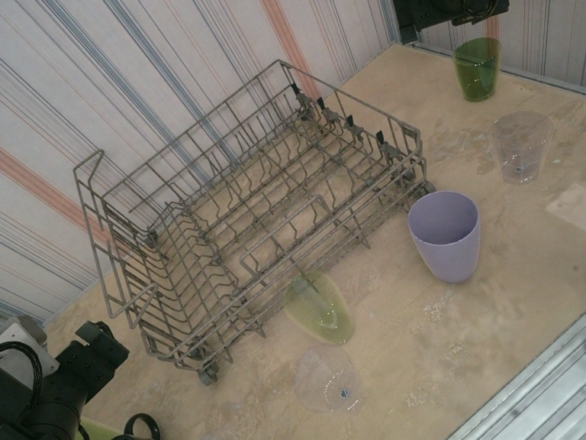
Q1. Please tell me the depth of the green cup at pixel (308, 307) as seen from the camera.
(A) 47.8 inches (B) 5.3 inches (C) 11.1 inches (D) 23.0 inches
A1. D

Q2. Please tell me the depth of pixel (173, 2) as seen from the camera.
(A) 18.5 inches (B) 11.8 inches (C) 28.9 inches
A2. C

Q3. Please tell me the depth of the black cup at pixel (143, 415) as seen from the camera.
(A) 23.4 inches (B) 10.8 inches (C) 5.0 inches
A3. A

Q4. Please tell me the depth of the grey wire dish rack at pixel (426, 189) as seen from the camera.
(A) 25.2 inches (B) 17.8 inches (C) 12.6 inches
A4. A

Q5. Please tell me the depth of pixel (104, 129) as seen from the camera.
(A) 18.4 inches (B) 31.1 inches
A5. B

Q6. Please tell me the depth of the clear cup at pixel (323, 370) as seen from the camera.
(A) 4.4 inches (B) 45.9 inches (C) 21.0 inches (D) 9.6 inches
A6. C

Q7. If I drew a straight line from the green cup at pixel (308, 307) to the purple cup at pixel (439, 216), how long would it be?
(A) 4.9 inches (B) 17.4 inches (C) 9.2 inches
A7. C

